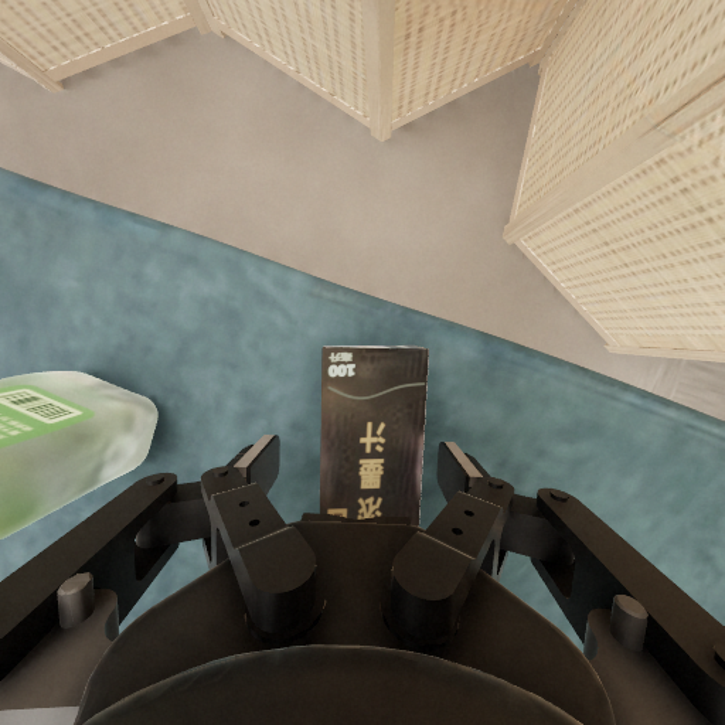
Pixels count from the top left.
* **depth of the black box at x=374, y=401 (m):** 0.129
* **nearest pick (point x=681, y=383, point x=43, y=712):** point x=43, y=712
* **viewer distance to point x=524, y=150 (m):** 0.813
* **the black box at x=374, y=401–point x=160, y=218 distance (m):** 1.069
